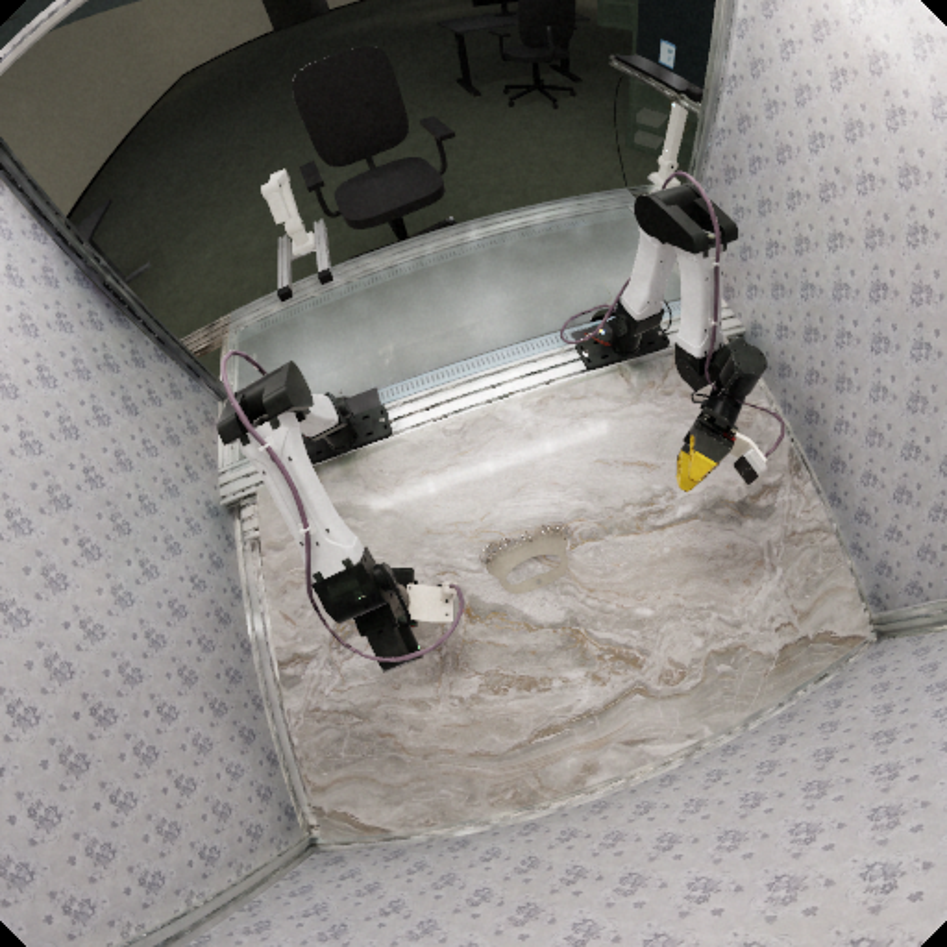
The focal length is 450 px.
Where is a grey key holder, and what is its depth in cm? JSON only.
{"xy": [544, 546], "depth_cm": 74.4}
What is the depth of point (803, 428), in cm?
77.2
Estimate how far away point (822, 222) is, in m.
0.513
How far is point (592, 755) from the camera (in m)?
0.606
